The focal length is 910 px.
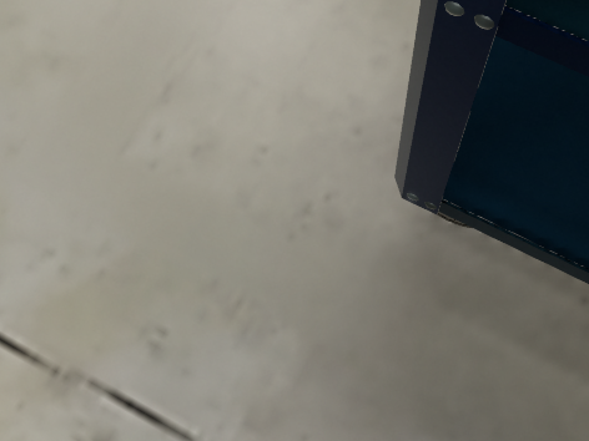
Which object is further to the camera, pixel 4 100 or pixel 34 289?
pixel 4 100

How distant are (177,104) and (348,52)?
0.681 ft

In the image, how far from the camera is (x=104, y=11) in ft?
3.62

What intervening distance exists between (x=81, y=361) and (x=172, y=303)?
0.12m

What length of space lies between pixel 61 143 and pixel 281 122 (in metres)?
0.26

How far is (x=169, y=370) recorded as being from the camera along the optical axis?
0.97 m

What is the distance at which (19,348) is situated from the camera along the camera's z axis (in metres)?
0.99

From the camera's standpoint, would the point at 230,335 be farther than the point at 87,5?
No

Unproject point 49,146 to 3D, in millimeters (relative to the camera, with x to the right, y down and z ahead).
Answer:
(-284, -86, 1057)

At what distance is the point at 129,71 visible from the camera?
42.52 inches

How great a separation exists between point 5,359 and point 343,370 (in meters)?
0.37

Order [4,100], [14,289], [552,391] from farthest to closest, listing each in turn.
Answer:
[4,100] > [14,289] > [552,391]

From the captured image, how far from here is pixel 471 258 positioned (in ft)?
3.26

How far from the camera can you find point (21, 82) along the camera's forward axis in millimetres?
1083

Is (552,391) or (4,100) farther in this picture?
(4,100)

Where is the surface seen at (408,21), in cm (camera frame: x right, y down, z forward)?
(13.3, -23.2, 108.1)

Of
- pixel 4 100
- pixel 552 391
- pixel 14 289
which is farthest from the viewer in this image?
pixel 4 100

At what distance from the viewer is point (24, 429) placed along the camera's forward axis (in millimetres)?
963

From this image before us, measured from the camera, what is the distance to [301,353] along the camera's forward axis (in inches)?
38.29

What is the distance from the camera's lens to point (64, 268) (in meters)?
1.01

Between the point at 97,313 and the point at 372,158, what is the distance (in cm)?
35.1

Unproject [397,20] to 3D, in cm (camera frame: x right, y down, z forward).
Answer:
(12.0, -23.4, 108.2)

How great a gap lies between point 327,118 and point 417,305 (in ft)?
0.78
